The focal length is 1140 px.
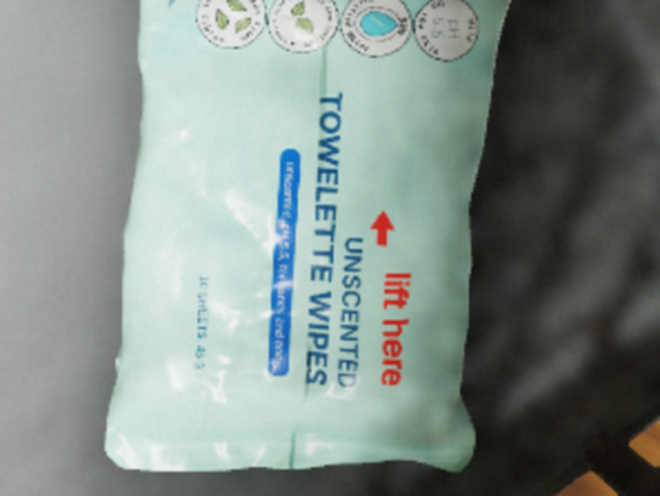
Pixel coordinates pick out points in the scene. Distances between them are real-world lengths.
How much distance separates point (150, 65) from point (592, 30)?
0.360 ft

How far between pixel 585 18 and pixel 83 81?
120 mm

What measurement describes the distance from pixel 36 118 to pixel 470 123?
0.317 feet

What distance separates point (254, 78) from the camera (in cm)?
23.8

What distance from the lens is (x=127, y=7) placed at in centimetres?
25.2

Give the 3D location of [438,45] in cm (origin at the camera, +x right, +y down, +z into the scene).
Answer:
(2.3, -4.3, 24.3)

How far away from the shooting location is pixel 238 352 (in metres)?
0.246

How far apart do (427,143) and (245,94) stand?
0.040 metres

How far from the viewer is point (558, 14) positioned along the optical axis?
0.276 meters

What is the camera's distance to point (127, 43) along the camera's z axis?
254 millimetres

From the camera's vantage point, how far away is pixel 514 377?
29.4 centimetres

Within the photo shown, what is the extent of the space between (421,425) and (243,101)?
0.264 ft

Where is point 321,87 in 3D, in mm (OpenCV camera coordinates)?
(-2, -34, 241)

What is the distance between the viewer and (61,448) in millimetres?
271

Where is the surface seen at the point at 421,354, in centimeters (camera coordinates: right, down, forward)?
(1.9, 2.2, 24.7)

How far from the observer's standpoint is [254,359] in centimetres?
24.5

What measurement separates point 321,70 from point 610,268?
9.7cm

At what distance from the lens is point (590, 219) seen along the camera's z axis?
289 millimetres
